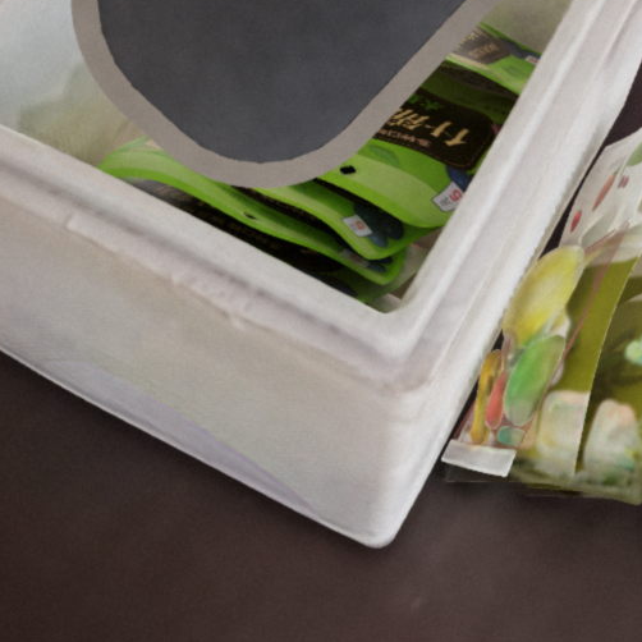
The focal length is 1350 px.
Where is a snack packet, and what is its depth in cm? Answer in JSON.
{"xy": [568, 267], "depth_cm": 56.0}
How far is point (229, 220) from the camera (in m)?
0.53
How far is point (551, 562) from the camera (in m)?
0.57
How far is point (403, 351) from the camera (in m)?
0.42
